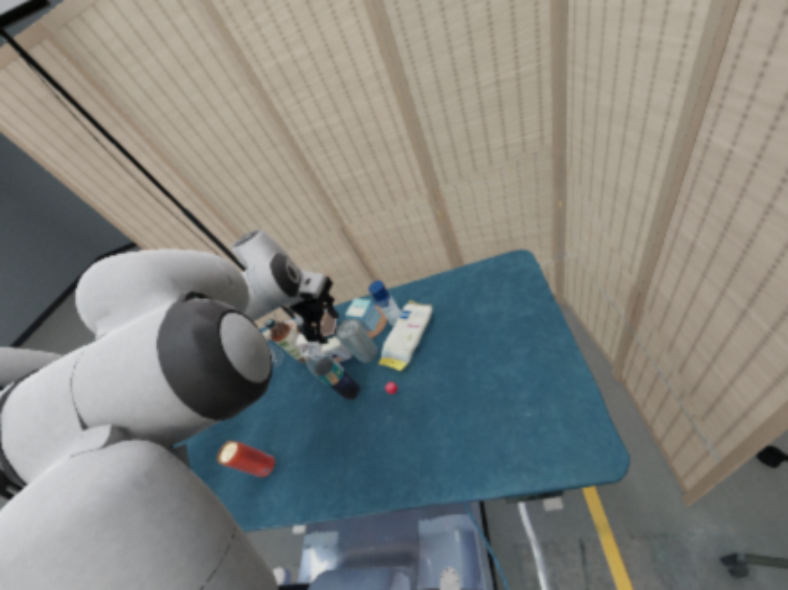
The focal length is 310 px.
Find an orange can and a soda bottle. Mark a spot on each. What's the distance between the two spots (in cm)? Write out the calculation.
Orange can: pixel (258, 457), depth ≈ 79.0 cm
Soda bottle: pixel (333, 373), depth ≈ 78.3 cm
Offset across the image ≈ 29.5 cm
Depth offset = 79.0 - 78.3 = 0.7 cm
Distance = √(offset across the image² + depth offset²) = √(29.5² + 0.7²) = 29.5 cm
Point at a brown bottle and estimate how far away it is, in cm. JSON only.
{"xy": [279, 331], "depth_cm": 93.1}
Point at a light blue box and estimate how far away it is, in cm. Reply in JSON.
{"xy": [369, 315], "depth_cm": 99.0}
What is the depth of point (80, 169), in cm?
122.7
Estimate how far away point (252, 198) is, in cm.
135.1
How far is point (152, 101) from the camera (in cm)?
107.1
